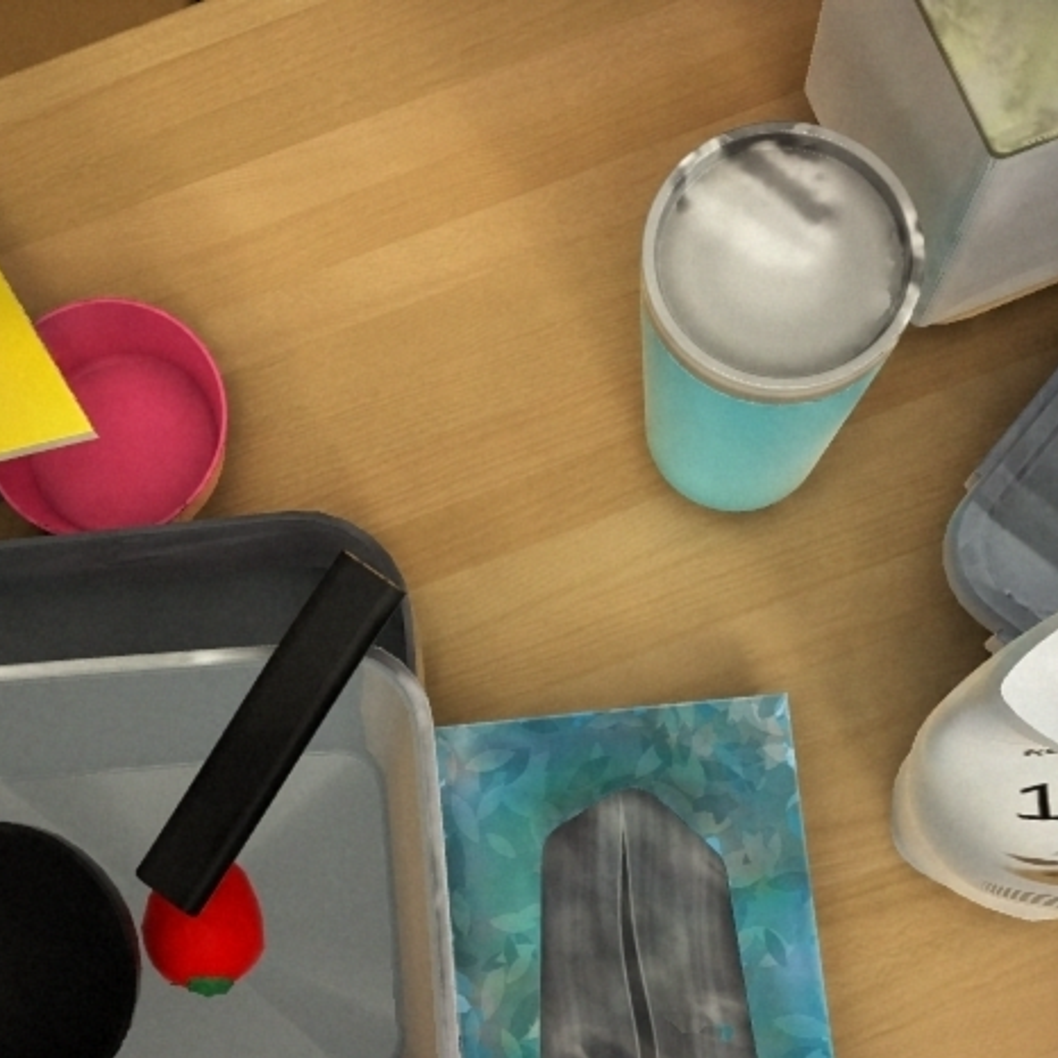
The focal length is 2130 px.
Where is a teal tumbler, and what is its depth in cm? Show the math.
Location: (729, 348)
Edge pixels: (640, 315), (912, 315)
Apparent span = 912 - 640 = 272 px
Actual span ~ 7.8 cm
Depth = focal length * actual span / apparent span = 2130 * 7.8 / 272 = 61.1 cm
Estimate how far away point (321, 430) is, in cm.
81.7
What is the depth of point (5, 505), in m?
0.819
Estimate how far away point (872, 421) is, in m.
0.802
